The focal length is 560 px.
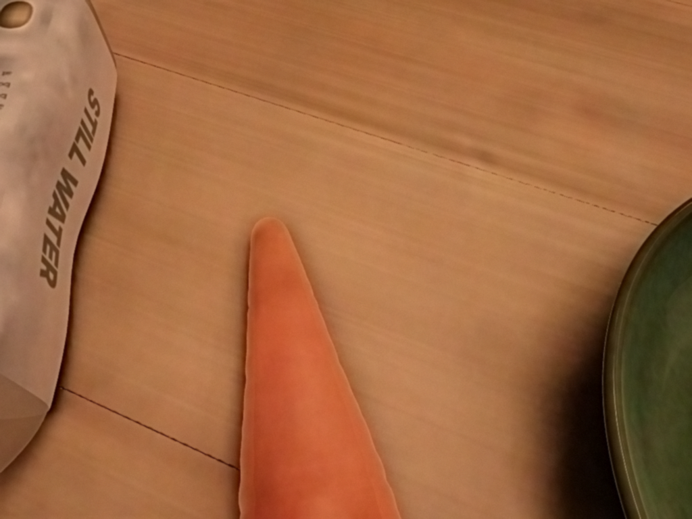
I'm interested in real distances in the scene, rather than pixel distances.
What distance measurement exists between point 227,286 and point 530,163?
13.6cm

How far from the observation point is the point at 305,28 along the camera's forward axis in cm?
28.1

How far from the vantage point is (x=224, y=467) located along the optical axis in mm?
174

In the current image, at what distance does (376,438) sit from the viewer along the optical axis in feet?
0.59

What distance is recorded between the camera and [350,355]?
0.634 ft

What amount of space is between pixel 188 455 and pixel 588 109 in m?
0.22

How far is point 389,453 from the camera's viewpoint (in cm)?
17.7

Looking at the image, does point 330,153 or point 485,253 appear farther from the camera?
point 330,153

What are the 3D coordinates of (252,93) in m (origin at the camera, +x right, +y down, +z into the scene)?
(-0.043, -0.076, 0.258)

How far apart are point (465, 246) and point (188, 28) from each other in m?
0.18

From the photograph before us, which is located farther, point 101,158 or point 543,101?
point 543,101

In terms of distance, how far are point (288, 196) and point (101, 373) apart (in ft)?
0.31

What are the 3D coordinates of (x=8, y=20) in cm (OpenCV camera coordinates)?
(-11.7, -8.3, 19.5)

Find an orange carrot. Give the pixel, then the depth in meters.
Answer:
(291, 401), 0.151 meters

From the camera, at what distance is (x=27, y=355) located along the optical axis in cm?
15.9

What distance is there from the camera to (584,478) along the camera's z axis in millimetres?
174

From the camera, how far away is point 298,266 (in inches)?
7.59

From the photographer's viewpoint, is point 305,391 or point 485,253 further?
point 485,253
